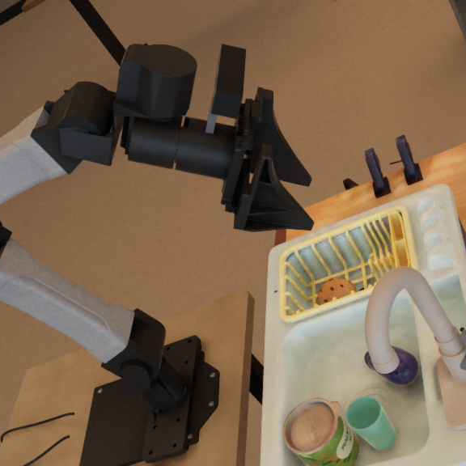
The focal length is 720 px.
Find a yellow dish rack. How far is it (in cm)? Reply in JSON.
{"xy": [400, 237], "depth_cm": 94.5}
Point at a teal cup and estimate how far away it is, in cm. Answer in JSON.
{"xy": [382, 429], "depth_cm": 74.8}
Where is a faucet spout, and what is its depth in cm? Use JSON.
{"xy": [462, 364], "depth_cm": 68.2}
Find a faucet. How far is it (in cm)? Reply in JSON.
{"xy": [459, 400], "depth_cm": 69.1}
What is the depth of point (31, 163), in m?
0.742
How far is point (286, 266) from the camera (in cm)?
97.3
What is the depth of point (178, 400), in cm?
102.0
